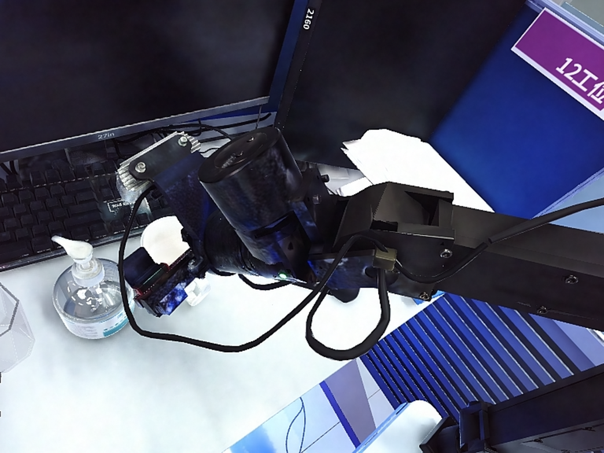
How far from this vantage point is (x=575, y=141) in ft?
1.898

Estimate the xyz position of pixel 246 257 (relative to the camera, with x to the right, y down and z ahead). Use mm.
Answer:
(-42, 24, 256)

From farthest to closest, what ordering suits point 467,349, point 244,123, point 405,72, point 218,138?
point 467,349 > point 244,123 > point 218,138 > point 405,72

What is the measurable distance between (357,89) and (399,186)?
49.2 cm

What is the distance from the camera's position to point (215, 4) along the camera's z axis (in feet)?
1.468

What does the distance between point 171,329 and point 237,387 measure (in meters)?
0.126

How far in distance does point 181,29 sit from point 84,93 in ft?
0.486

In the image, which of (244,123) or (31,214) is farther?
(244,123)

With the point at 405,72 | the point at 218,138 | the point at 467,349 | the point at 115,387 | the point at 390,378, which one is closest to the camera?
the point at 115,387

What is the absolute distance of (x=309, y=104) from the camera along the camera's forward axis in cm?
66.0

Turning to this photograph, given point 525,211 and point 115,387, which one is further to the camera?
point 525,211

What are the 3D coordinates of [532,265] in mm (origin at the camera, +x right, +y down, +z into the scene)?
(129, 22, 186)

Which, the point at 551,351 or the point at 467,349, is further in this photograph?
the point at 467,349

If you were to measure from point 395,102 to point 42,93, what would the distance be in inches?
23.02

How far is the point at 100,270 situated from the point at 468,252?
0.379 metres

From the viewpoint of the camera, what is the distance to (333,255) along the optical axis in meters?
0.214

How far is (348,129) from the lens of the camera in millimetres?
722

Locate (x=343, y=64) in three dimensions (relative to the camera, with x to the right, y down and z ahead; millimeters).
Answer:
(75, -293, 607)

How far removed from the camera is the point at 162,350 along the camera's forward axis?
470 millimetres

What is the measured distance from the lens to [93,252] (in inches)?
20.41

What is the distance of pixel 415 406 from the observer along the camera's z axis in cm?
54.7

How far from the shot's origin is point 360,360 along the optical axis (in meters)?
1.358

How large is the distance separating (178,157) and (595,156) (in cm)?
66.6
